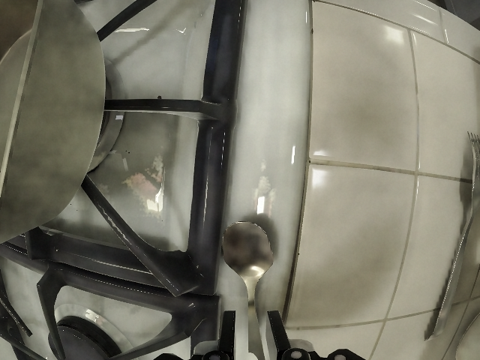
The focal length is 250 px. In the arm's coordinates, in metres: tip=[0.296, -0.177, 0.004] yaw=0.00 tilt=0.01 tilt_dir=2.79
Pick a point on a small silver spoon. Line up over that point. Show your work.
Small silver spoon: pixel (241, 244)
Spot straight below the gripper: (250, 310)
Offset right in the image ≈ -0.006 m
Offset up in the image ≈ 0.046 m
Image right, in the arm's axes = (cos(yaw), sin(yaw)) = (cos(0.00), sin(0.00)) = (1.000, 0.000)
Image up, in the arm's axes = (-sin(yaw), cos(yaw)) = (0.000, 1.000)
Move = offset right * image right + offset up * image up = -0.006 * (1.000, 0.000) + 0.046 * (0.000, 1.000) = (-0.006, 0.046) m
Target = tip + move = (0.296, -0.177) + (-0.006, 0.046) = (0.290, -0.131) m
Length of the move = sqrt((-0.006)^2 + 0.046^2) = 0.046 m
Lined up before moving (within 0.02 m)? 0.046 >= 0.02, so no
